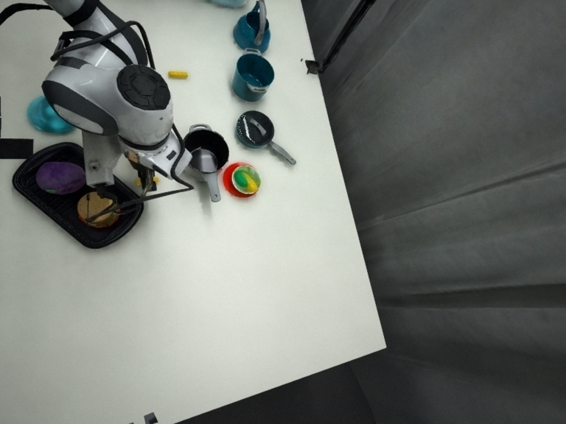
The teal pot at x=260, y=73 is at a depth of 94.7 centimeters.
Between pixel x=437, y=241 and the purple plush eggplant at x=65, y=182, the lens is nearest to the purple plush eggplant at x=65, y=182.
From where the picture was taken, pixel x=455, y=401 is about 104.9 centimeters away.
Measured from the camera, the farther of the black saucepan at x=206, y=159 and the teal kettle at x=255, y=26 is the teal kettle.
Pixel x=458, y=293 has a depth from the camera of 92.6 centimeters.
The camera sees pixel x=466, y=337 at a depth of 91.3 centimeters.
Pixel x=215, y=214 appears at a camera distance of 80.1 centimeters.
